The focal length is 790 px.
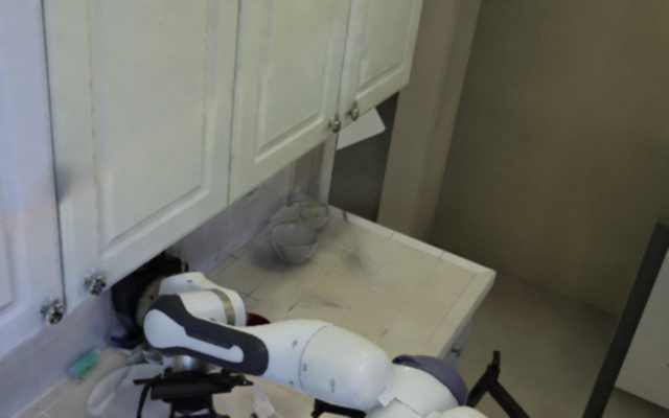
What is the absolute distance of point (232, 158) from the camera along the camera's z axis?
136.4cm

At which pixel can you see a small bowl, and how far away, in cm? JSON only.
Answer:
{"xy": [307, 213], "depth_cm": 228.4}

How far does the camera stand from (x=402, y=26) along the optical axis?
1.828 m

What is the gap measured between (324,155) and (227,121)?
1132 mm

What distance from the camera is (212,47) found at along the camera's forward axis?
47.02 inches

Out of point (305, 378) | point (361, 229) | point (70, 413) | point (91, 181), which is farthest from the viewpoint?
point (361, 229)

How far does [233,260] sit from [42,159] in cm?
114.1

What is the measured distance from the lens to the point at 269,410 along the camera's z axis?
1.417 metres

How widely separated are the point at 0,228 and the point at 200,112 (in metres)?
0.382

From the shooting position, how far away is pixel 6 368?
1493 mm

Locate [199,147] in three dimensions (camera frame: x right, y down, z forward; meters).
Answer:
(-0.215, -0.097, 1.252)

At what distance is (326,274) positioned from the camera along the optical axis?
2.075 metres

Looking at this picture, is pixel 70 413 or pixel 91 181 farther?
pixel 70 413

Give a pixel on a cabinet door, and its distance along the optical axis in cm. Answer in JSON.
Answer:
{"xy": [148, 159], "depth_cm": 114.6}

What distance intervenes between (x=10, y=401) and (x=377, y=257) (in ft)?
3.306

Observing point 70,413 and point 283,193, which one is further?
point 283,193

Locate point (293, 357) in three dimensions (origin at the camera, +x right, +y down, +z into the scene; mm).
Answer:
(-60, 215, 1139)

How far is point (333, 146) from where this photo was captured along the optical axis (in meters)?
2.472

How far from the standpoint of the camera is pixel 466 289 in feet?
6.849
